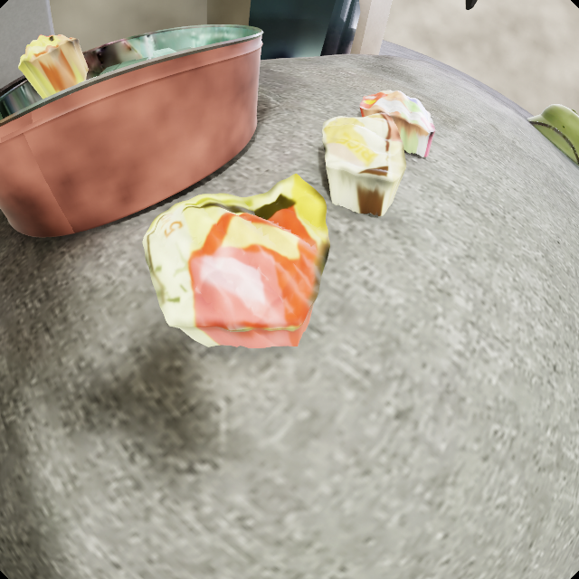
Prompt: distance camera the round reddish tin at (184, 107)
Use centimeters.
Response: 10.5

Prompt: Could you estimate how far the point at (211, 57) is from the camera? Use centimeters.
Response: 9.5

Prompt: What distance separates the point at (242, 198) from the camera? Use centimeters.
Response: 9.3

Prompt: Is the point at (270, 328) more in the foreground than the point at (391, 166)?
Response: yes

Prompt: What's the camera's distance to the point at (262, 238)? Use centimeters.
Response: 7.6

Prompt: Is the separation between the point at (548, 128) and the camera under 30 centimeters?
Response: no

